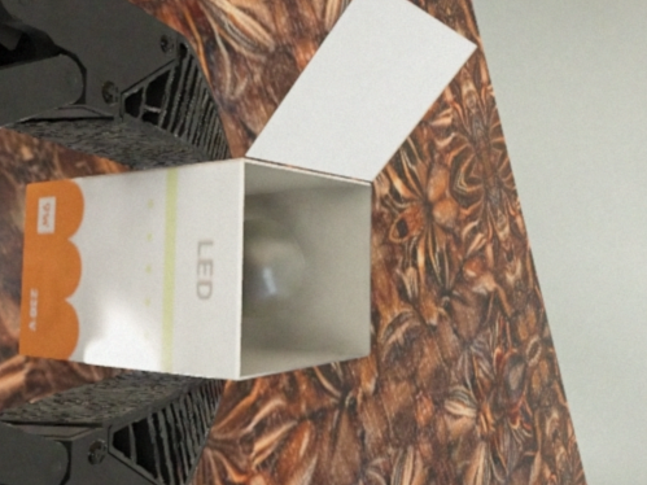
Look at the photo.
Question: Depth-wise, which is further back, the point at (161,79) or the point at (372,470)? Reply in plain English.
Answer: The more distant is the point at (372,470).

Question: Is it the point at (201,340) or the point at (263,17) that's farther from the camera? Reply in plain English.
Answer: The point at (263,17) sits farther back.

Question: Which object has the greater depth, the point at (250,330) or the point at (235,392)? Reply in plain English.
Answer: That's the point at (235,392).

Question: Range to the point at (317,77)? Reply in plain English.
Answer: Its depth is about 145 mm.

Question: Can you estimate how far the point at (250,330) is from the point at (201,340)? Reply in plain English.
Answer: I'd say 60 mm.

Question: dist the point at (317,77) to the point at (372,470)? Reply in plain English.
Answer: It's about 282 mm.

